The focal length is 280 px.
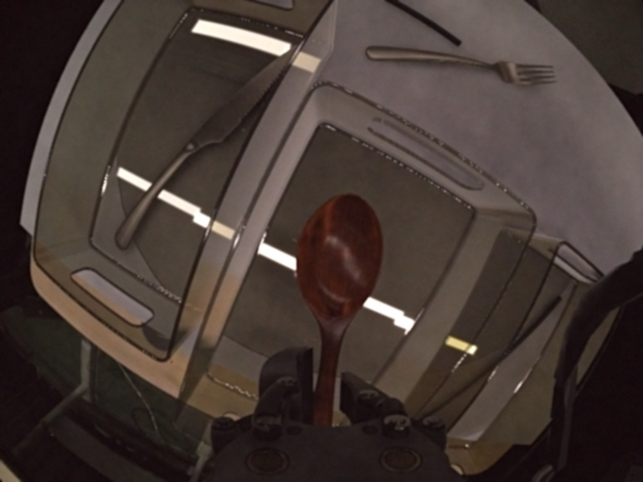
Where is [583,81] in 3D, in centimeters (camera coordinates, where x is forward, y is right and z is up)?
(18.1, 30.9, 18.8)

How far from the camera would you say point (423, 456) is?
61 mm

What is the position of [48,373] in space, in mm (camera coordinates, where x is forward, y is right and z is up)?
(944, -1649, -803)

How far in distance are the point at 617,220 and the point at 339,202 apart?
0.381m

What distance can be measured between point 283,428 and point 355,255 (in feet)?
0.295

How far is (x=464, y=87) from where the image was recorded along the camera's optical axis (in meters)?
0.192

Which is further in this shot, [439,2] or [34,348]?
[34,348]

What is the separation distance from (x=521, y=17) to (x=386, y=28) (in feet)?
0.567

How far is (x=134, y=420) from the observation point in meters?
0.979

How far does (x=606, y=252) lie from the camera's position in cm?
21.4

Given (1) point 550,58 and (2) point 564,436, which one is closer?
(2) point 564,436

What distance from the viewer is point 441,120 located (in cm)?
19.8

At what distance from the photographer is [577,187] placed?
0.204 m

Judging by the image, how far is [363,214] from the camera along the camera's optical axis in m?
0.130

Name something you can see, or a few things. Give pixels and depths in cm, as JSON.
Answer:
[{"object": "table knife", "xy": [258, 89], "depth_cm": 18.4}, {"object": "brown wooden spoon", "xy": [350, 258], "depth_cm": 14.3}, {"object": "silver fork", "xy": [502, 67], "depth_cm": 18.5}]

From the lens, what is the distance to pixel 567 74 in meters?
0.181

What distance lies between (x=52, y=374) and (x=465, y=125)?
6.836ft

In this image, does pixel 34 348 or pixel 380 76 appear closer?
pixel 380 76
